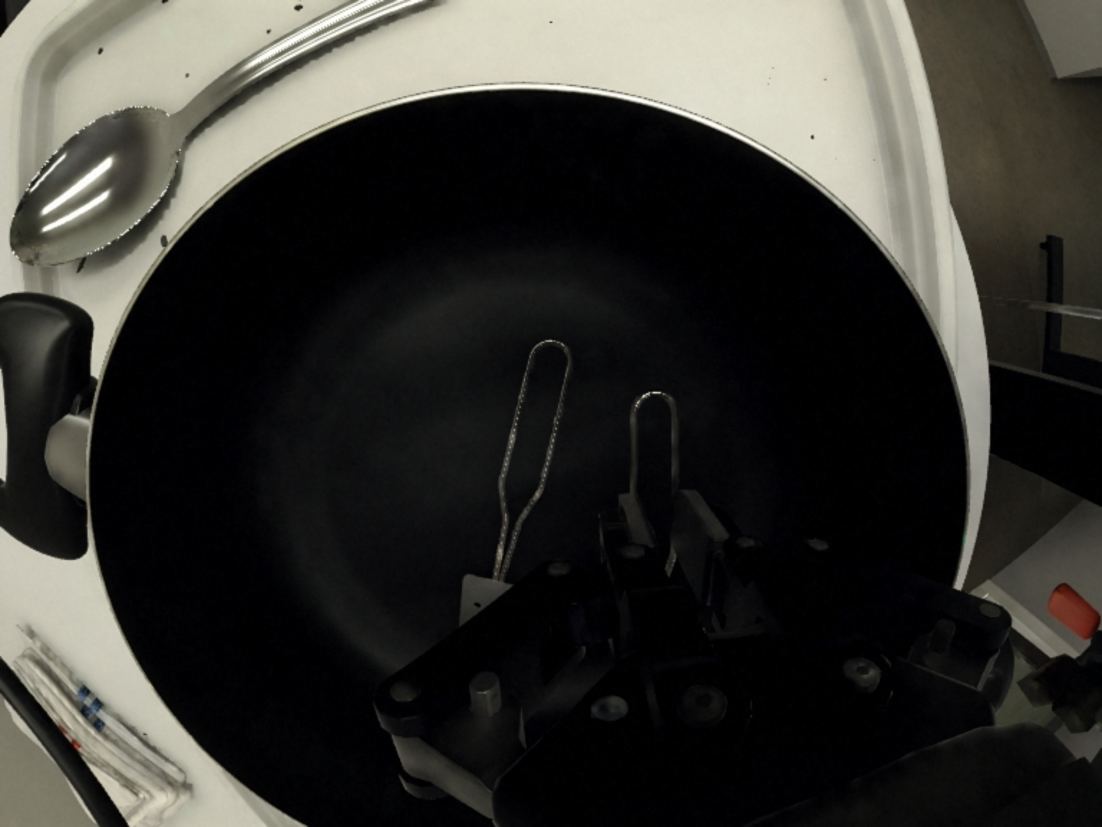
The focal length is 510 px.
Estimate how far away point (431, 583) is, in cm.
21.2
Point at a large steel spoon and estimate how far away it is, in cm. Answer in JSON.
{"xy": [122, 154], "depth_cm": 15.7}
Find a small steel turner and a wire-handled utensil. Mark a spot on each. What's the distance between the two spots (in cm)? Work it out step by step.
Small steel turner: pixel (492, 590), depth ~ 20.9 cm
Wire-handled utensil: pixel (632, 451), depth ~ 15.5 cm
Gap in the image plane ~ 8.2 cm
Depth gap = 20.9 - 15.5 = 5.4 cm
Distance = sqrt(gap in the image plane**2 + depth gap**2) = sqrt(8.2**2 + 5.4**2) = 9.8 cm
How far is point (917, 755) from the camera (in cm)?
2.9
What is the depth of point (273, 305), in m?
0.148
